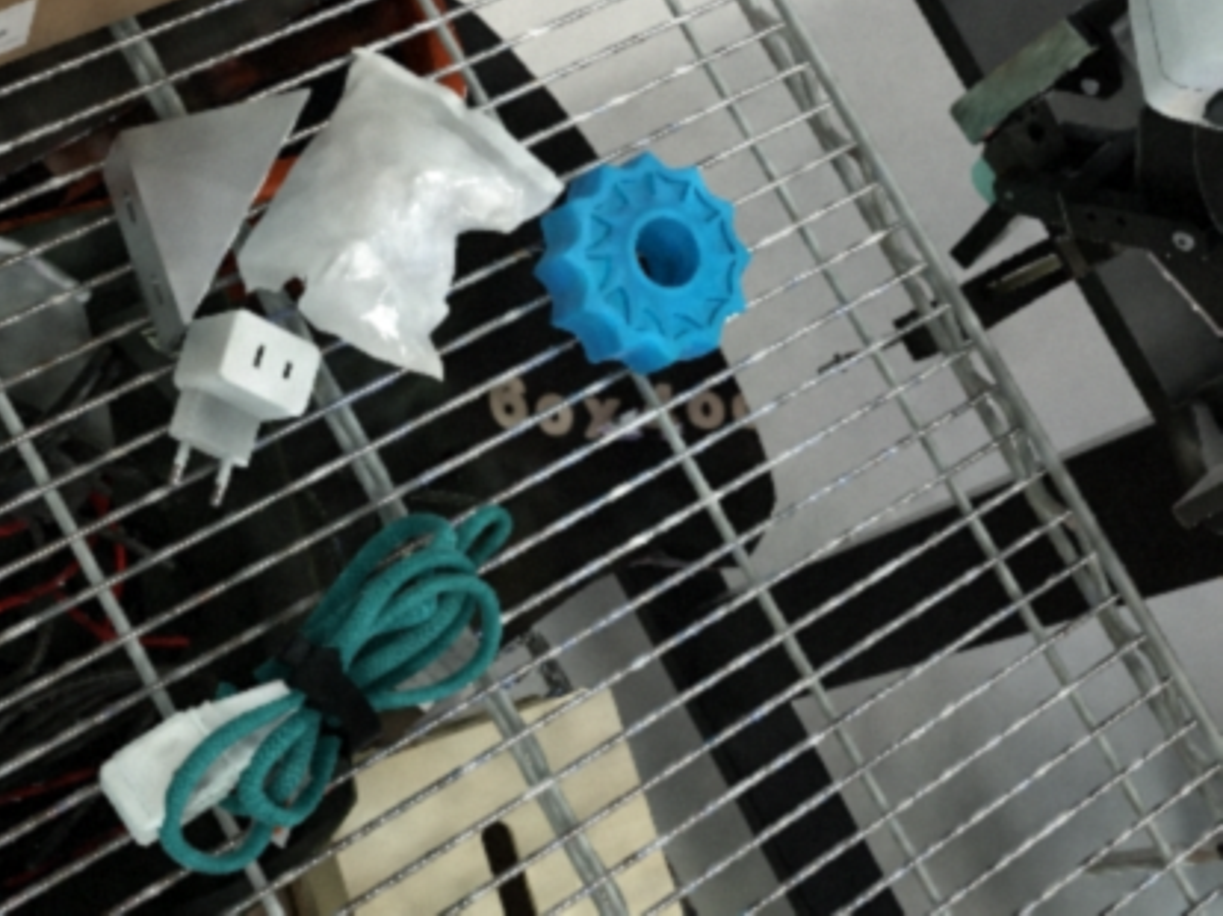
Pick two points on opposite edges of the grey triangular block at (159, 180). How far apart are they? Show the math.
Real size ≈ 5.6 cm
Edges: (109, 154), (241, 224)
Size in pixels = √((241 - 109)² + (224 - 154)²) = 149 px
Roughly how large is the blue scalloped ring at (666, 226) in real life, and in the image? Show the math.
Real size ≈ 8.1 cm
Edges: (605, 163), (679, 360)
Size in pixels = √((679 - 605)² + (360 - 163)²) = 210 px
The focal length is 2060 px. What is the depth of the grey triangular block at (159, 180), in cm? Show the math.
Distance = focal length × real size / size in pixels = 2060 × 5.6 / 149 = 77.4 cm
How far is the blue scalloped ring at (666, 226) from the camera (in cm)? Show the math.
Distance = focal length × real size / size in pixels = 2060 × 8.1 / 210 = 79.5 cm
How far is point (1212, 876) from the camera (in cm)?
164.7
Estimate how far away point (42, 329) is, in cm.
83.6
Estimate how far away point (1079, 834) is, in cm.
161.9
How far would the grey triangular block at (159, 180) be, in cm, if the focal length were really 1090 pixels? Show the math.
Distance = focal length × real size / size in pixels = 1090 × 5.6 / 149 = 41.0 cm
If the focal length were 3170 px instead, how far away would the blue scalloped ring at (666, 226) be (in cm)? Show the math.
Distance = focal length × real size / size in pixels = 3170 × 8.1 / 210 = 122.3 cm
